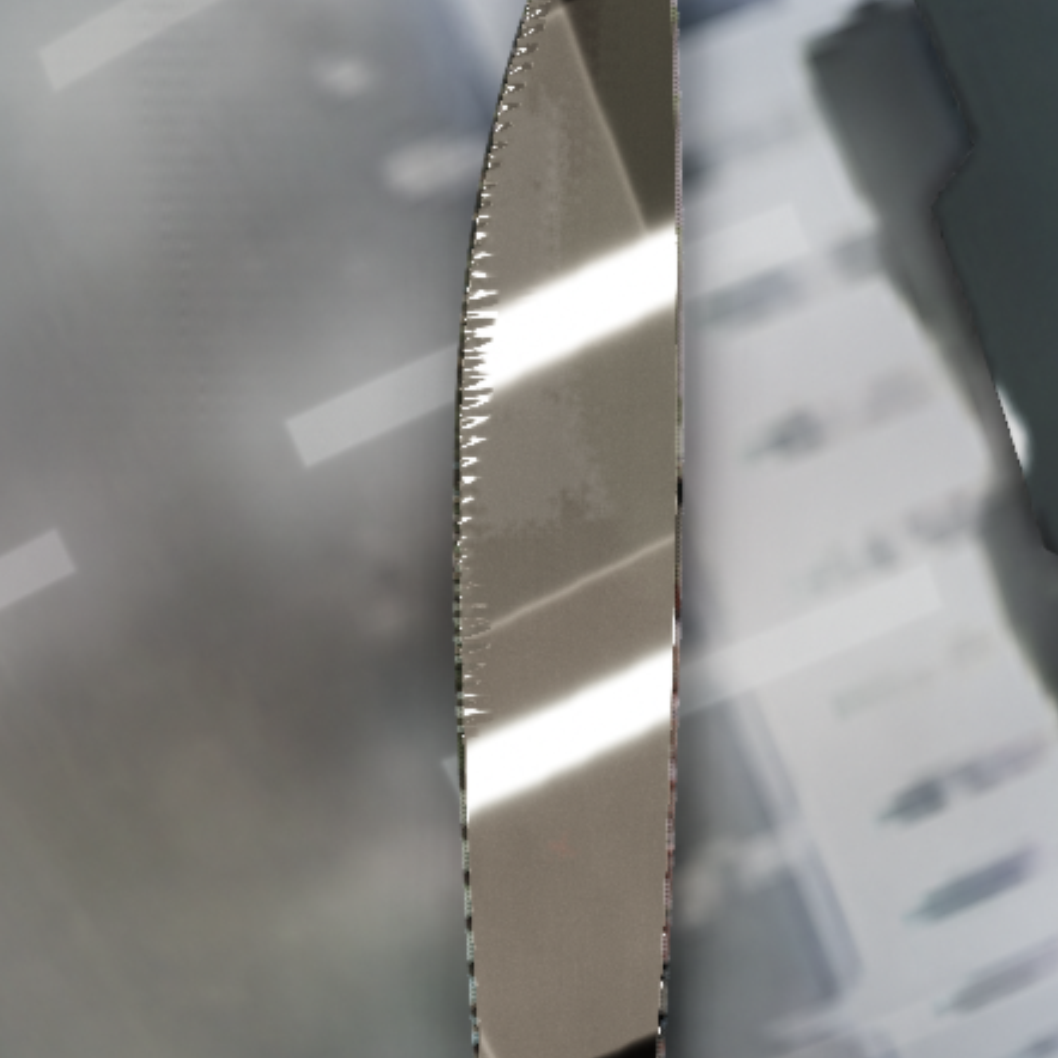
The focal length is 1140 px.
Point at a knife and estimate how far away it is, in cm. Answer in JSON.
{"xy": [597, 293], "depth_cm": 7.9}
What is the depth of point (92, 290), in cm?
8.3
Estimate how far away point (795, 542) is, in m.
0.087
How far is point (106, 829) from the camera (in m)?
0.094
